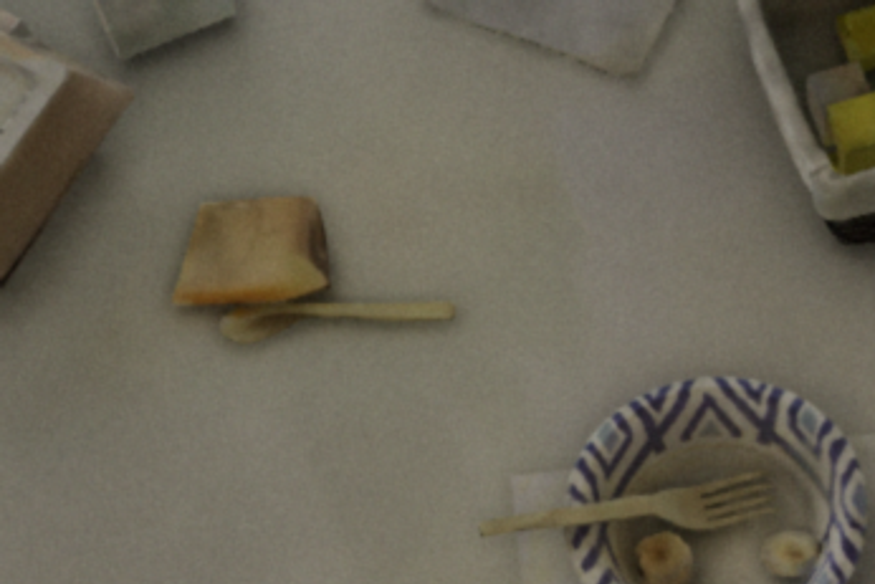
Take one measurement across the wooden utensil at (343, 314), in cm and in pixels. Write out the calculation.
True size ≈ 12.1 cm
Endpoints: (220, 326), (454, 304)
Size in the image = √((454 - 220)² + (326 - 304)²) = 235 px
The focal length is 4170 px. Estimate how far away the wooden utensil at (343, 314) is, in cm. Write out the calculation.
Depth = focal length × true size / size in the image = 4170 × 12.1 / 235 = 214.7 cm
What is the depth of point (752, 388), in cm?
209.4
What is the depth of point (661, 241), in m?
2.172
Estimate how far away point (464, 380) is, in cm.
214.0
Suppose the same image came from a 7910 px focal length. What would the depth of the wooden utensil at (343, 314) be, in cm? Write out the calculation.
Depth = focal length × true size / size in the image = 7910 × 12.1 / 235 = 407.3 cm
